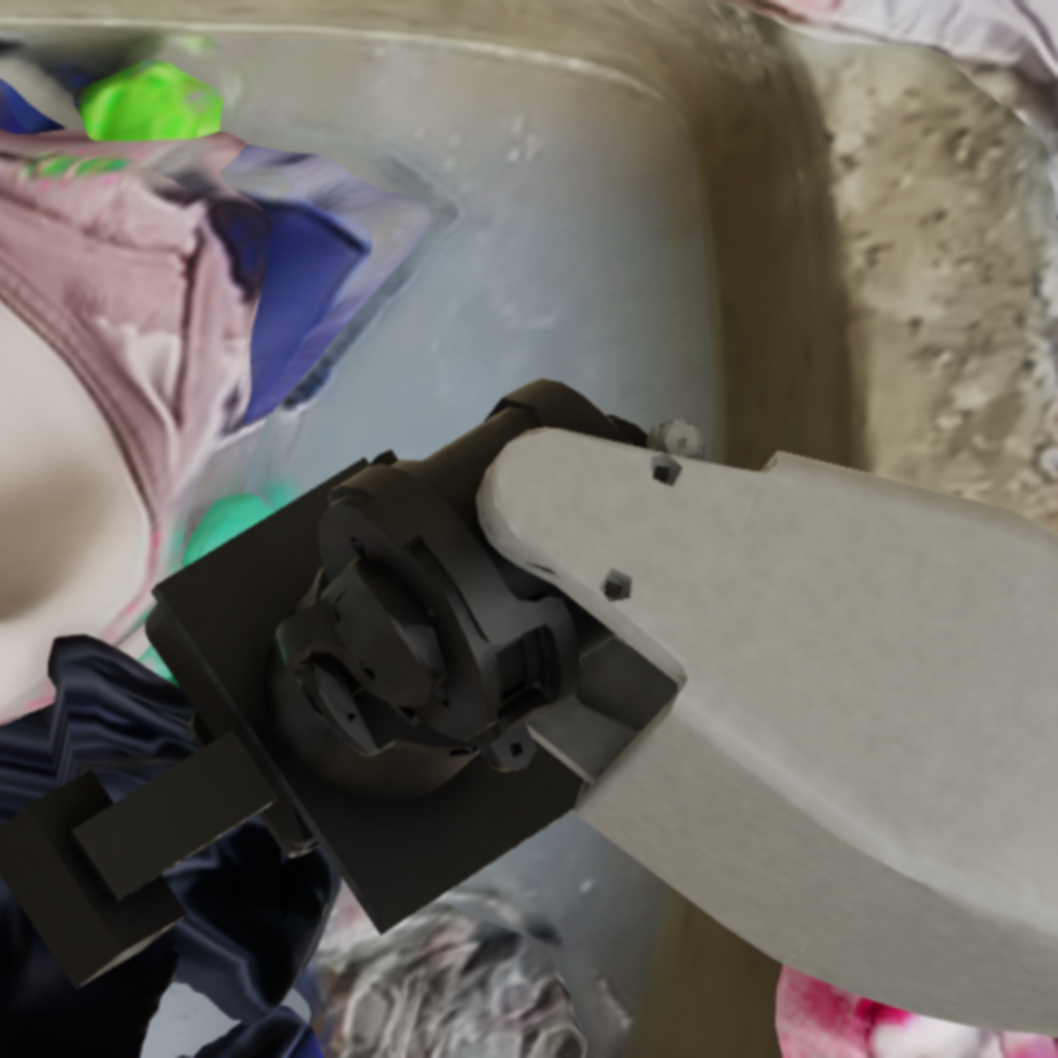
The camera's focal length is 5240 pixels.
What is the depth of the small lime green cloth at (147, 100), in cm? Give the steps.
Actual size ≈ 4.7 cm
Opposite edges: (74, 100), (221, 100)
Size in pixels = 221 - 74 = 147 px
Distance = focal length · actual size / size in pixels = 5240 · 4.7 / 147 = 167.5 cm
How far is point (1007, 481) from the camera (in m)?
1.571
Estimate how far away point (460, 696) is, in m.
1.166
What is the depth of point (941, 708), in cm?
114.1
